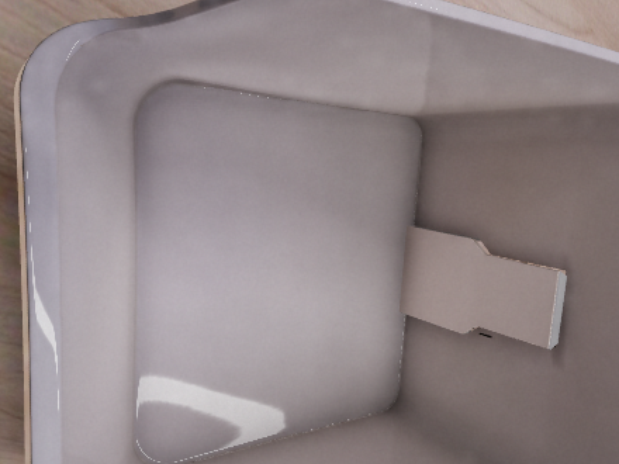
I need to know which is nearer the camera, the point at 367,4 or the point at 272,138.
point at 367,4

whats closer to the camera the point at 26,49 or the point at 225,229
point at 26,49

Please compute the straight-line distance between the point at 272,138 and the point at 132,128. [meters] Round it.
0.05

In this picture, how far from the camera is the point at 365,100, in meters? Round it.
0.20

Estimate depth: the point at 580,175. [meters] Round it.
0.18

